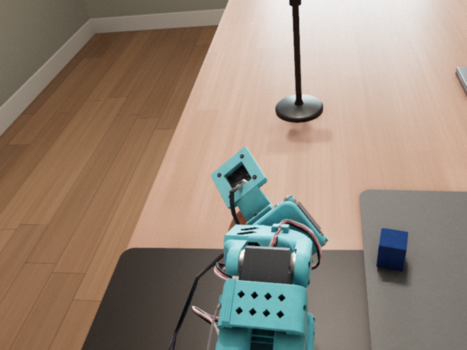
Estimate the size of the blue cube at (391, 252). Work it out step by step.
True span ≈ 4.5 cm
Edge pixels: (389, 269), (395, 229)
Apparent span = √((395 − 389)² + (269 − 229)²) = 40 px
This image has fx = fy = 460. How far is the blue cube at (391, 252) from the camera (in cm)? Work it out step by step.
Distance = focal length × true span / apparent span = 460 × 4.5 / 40 = 51.8 cm
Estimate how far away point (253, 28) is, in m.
1.139
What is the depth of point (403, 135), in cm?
71.8
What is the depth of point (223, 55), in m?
1.033
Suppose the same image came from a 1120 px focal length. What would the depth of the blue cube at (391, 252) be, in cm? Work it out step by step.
Distance = focal length × true span / apparent span = 1120 × 4.5 / 40 = 126.0 cm
